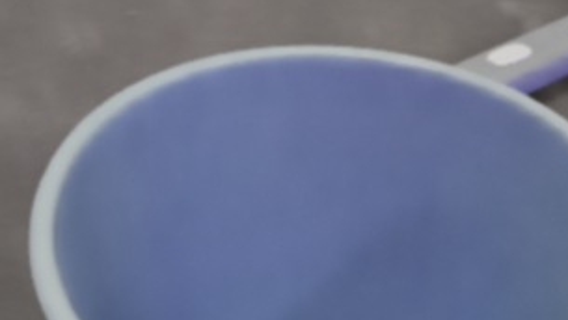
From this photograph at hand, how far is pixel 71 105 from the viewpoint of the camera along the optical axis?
0.341 meters

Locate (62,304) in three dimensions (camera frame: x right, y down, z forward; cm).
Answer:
(-2.6, 1.7, 13.2)

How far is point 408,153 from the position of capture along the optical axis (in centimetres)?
18.4

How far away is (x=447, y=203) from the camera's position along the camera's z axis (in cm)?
18.5

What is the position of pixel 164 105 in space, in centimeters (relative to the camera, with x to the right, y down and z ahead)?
(-1.8, -0.8, 17.0)

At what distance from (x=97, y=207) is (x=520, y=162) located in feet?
0.214

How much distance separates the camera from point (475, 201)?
7.14 inches

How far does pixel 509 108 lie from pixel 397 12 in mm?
228

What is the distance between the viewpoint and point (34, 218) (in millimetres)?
143

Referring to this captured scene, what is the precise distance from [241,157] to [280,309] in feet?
0.116

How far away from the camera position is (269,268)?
198mm

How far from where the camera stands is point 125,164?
0.168 m

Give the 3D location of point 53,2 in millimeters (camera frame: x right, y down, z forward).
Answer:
(-79, -54, 386)

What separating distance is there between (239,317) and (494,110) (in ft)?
0.204

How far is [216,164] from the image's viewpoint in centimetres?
18.2

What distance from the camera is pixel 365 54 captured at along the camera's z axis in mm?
178

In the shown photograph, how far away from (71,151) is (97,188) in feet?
0.035
